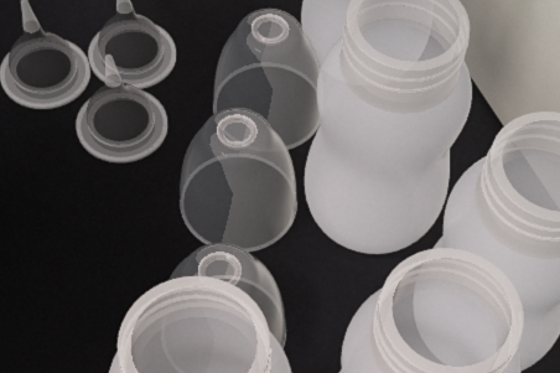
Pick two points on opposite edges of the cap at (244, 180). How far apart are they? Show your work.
Physical span ≈ 4.1 cm
Endpoints: (181, 180), (295, 180)
Span in pixels = 295 − 181 = 114 px
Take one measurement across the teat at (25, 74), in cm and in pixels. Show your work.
Physical span ≈ 3.2 cm
Endpoints: (7, 95), (60, 37)
Span in pixels = √((60 − 7)² + (95 − 37)²) = 79 px
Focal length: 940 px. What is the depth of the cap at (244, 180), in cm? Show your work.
Distance = focal length × physical span ÷ span in pixels = 940 × 4.1 ÷ 114 = 33.8 cm
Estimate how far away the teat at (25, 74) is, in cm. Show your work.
Distance = focal length × physical span ÷ span in pixels = 940 × 3.2 ÷ 79 = 38.1 cm
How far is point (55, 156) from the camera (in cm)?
36.7
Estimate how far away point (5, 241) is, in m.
0.349
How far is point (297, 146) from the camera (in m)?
0.377
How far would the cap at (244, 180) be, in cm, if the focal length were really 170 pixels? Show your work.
Distance = focal length × physical span ÷ span in pixels = 170 × 4.1 ÷ 114 = 6.1 cm
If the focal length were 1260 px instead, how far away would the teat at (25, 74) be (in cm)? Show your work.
Distance = focal length × physical span ÷ span in pixels = 1260 × 3.2 ÷ 79 = 51.0 cm
